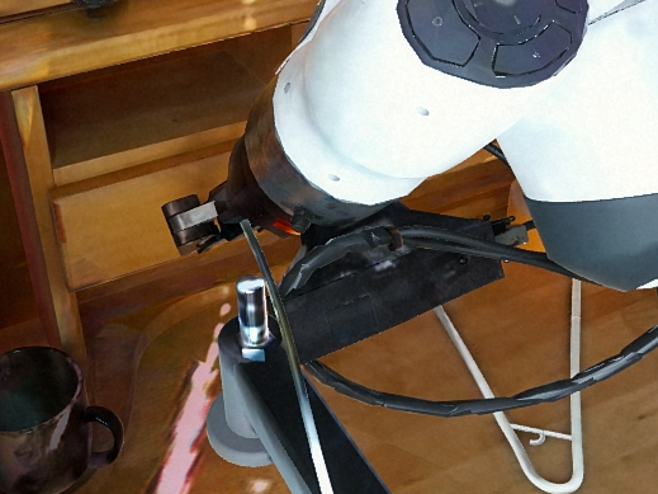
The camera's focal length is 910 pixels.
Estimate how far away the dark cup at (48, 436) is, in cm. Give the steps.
Physical size ~ 11.2 cm
Endpoints: (0, 353), (74, 482)
Size in the image = sqrt((74 - 0)**2 + (482 - 353)**2) = 149 px
Depth = focal length * physical size / size in the image = 910 * 11.2 / 149 = 68.4 cm
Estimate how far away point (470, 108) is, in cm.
33.0
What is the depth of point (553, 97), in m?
0.388
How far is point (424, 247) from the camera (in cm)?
45.7
